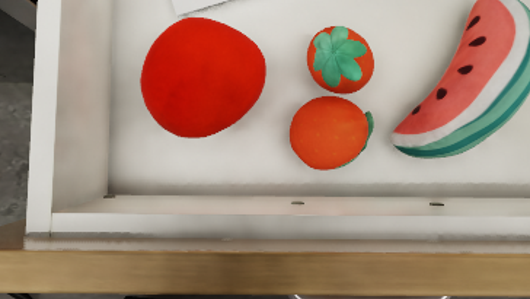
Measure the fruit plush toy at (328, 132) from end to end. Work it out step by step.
Physical size ≈ 5.3 cm
Endpoints: (294, 115), (362, 150)
Size in pixels = √((362 - 294)² + (150 - 115)²) = 76 px
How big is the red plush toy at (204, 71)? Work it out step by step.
Physical size ≈ 7.5 cm
Endpoints: (173, 134), (228, 24)
Size in pixels = √((228 - 173)² + (134 - 24)²) = 123 px
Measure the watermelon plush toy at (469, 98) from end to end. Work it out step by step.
Physical size ≈ 11.8 cm
Endpoints: (431, 158), (528, 7)
Size in pixels = √((528 - 431)² + (158 - 7)²) = 179 px
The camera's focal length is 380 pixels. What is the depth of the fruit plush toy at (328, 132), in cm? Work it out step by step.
Distance from the camera = focal length · physical size / size in pixels = 380 · 5.3 / 76 = 26.5 cm
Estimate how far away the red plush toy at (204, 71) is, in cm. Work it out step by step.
Distance from the camera = focal length · physical size / size in pixels = 380 · 7.5 / 123 = 23.2 cm
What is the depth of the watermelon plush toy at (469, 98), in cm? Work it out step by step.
Distance from the camera = focal length · physical size / size in pixels = 380 · 11.8 / 179 = 25.1 cm
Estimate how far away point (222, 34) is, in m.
0.22
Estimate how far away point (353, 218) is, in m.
0.20
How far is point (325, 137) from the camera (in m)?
0.25
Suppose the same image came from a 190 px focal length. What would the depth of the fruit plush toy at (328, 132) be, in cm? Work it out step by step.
Distance from the camera = focal length · physical size / size in pixels = 190 · 5.3 / 76 = 13.2 cm
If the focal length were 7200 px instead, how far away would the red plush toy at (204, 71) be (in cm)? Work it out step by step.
Distance from the camera = focal length · physical size / size in pixels = 7200 · 7.5 / 123 = 439.0 cm
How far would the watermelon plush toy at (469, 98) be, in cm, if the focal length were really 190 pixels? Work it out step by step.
Distance from the camera = focal length · physical size / size in pixels = 190 · 11.8 / 179 = 12.5 cm
